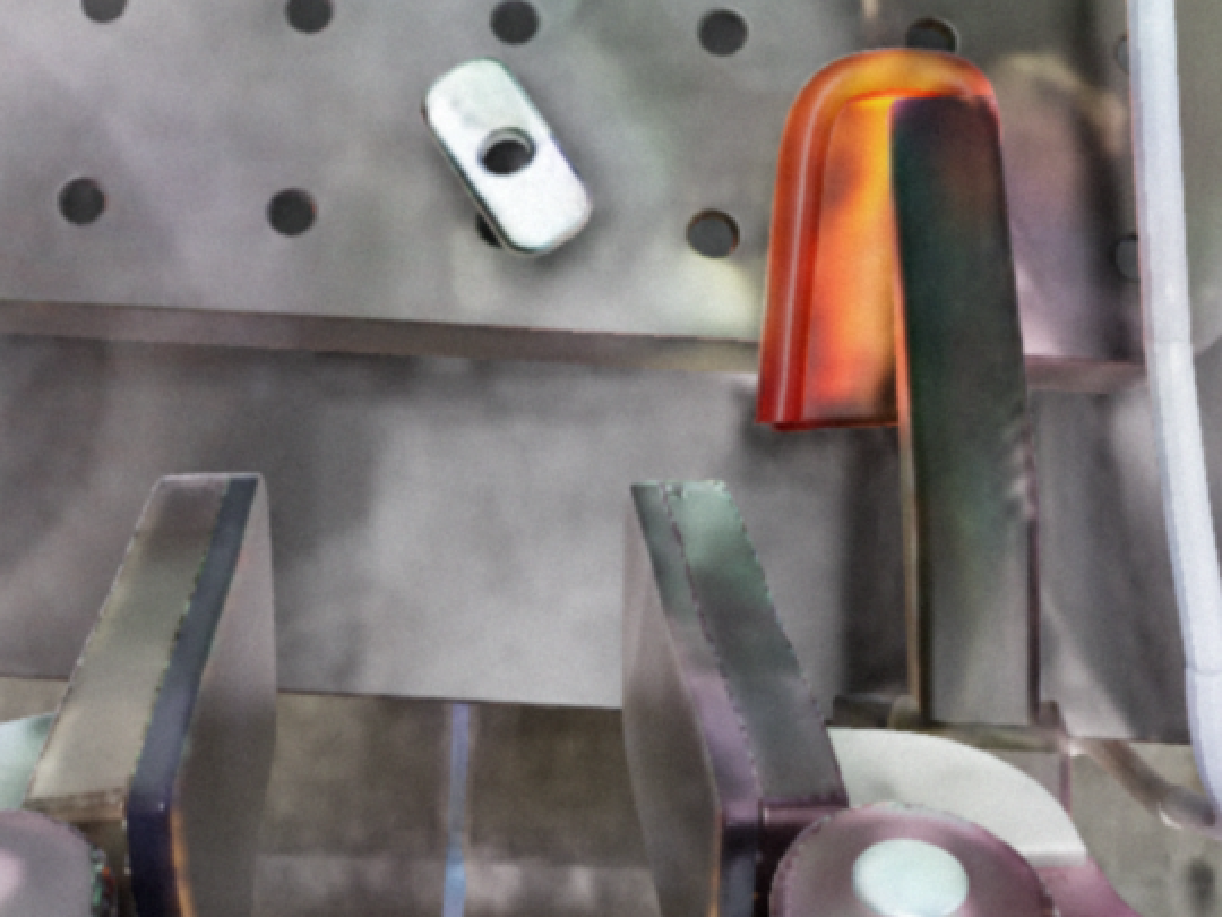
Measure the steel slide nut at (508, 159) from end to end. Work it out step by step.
Real size ≈ 2.5 cm
Edges: (448, 70), (563, 242)
Size in pixels = √((563 − 448)² + (242 − 70)²) = 207 px
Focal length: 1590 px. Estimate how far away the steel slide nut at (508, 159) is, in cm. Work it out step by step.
Depth = focal length × real size ÷ size in pixels = 1590 × 2.5 ÷ 207 = 19.2 cm
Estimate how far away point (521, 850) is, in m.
1.00
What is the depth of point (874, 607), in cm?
19.9
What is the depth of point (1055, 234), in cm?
19.3
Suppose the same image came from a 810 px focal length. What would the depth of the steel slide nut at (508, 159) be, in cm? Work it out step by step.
Depth = focal length × real size ÷ size in pixels = 810 × 2.5 ÷ 207 = 9.8 cm
